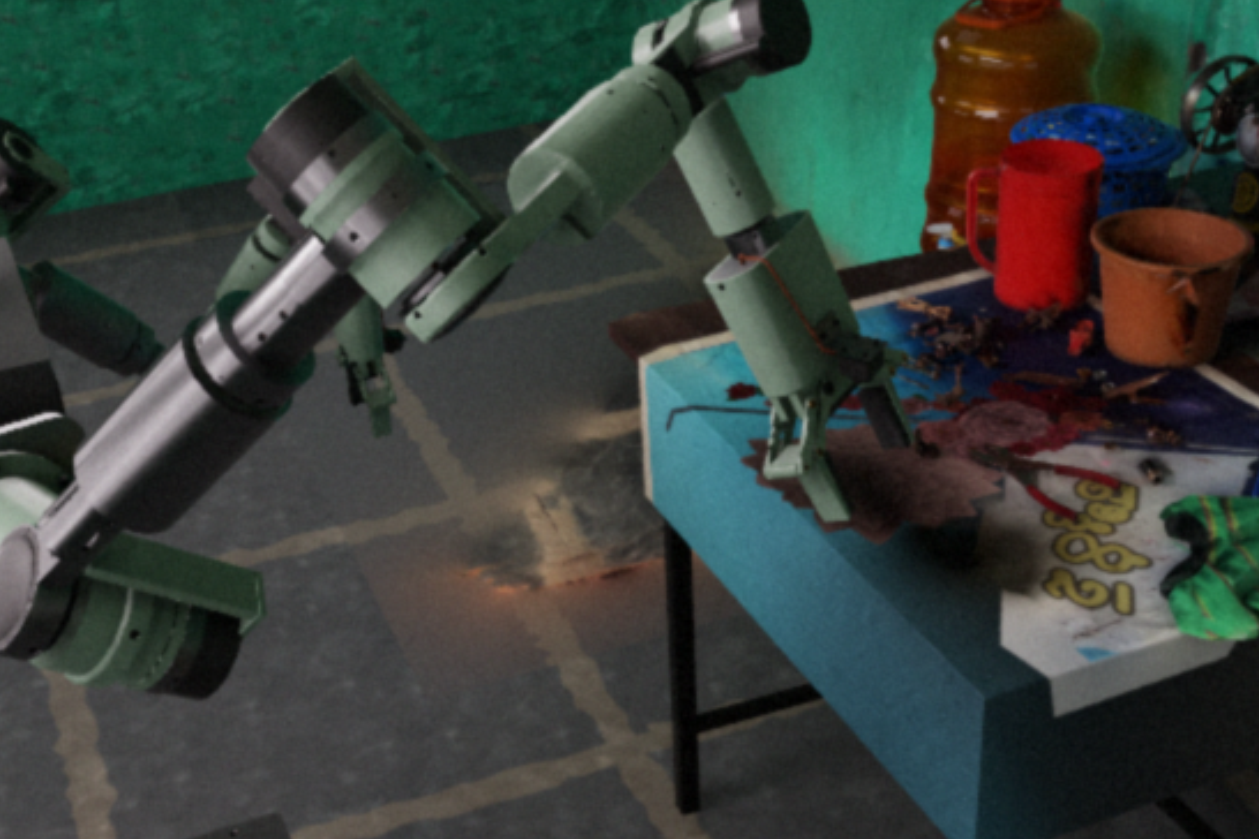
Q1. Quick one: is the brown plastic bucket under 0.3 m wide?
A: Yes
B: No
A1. A

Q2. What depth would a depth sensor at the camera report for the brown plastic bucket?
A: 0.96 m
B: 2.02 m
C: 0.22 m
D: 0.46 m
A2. B

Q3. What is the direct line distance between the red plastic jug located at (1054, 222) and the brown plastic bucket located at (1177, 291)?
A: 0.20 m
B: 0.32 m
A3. A

